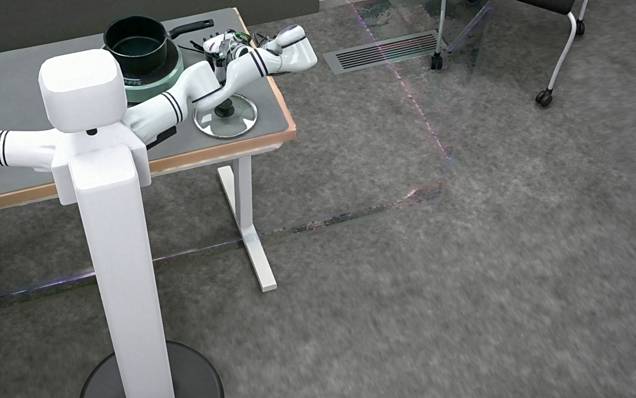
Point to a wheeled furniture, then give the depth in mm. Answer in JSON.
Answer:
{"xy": [545, 99], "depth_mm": 4021}

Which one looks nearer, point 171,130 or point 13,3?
point 171,130

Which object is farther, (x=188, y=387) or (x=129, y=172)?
(x=188, y=387)

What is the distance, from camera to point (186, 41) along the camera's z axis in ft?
10.165

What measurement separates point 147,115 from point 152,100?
5.1cm

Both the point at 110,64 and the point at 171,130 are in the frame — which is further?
the point at 171,130

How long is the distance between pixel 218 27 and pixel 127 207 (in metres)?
1.196

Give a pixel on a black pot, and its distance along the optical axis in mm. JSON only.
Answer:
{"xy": [129, 49], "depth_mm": 2951}

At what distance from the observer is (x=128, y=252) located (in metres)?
2.239

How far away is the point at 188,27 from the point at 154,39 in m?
0.152

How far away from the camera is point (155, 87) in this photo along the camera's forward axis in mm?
2867

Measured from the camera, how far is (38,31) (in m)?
3.955

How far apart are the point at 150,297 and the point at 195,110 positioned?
2.323 feet

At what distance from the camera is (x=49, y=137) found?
7.115 feet

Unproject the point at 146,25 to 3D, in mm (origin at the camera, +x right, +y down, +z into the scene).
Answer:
(-540, -547, 2955)

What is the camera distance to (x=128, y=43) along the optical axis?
9.746 feet

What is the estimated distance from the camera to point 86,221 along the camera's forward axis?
6.933 ft

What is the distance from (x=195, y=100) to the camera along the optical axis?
7.588 ft

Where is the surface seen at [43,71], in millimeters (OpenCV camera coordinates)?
(-590, -273, 2017)
